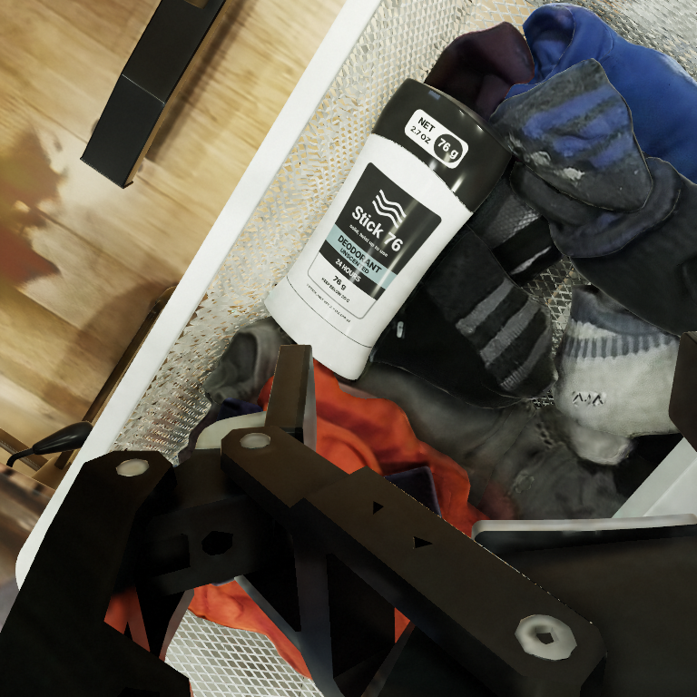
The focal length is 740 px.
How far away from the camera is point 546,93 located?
1.058 feet

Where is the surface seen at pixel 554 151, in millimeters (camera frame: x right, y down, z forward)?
(92, -87, 330)

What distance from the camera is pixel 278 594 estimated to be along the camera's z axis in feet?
0.387

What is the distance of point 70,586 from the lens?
3.50 inches

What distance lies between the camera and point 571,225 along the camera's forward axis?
368 mm

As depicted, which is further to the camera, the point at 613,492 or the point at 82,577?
the point at 613,492

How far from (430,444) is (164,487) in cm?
31.1

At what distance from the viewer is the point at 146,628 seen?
0.369ft

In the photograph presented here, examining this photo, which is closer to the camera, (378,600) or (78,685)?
(78,685)

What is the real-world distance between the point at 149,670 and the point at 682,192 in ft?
1.041

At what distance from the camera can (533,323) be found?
14.80 inches

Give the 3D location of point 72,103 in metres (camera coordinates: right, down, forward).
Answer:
(-0.407, -0.362, 1.096)

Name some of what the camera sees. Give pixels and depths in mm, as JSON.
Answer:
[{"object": "striped sock", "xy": [521, 335], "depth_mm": 370}, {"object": "black sock", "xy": [444, 355], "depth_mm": 388}, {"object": "white container", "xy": [376, 261], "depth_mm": 368}]

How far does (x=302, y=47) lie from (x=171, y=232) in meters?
0.335

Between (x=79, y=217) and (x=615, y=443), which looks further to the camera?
(x=79, y=217)

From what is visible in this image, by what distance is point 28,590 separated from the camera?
0.089 metres

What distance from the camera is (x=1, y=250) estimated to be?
1173 millimetres

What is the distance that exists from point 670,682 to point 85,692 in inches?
2.34
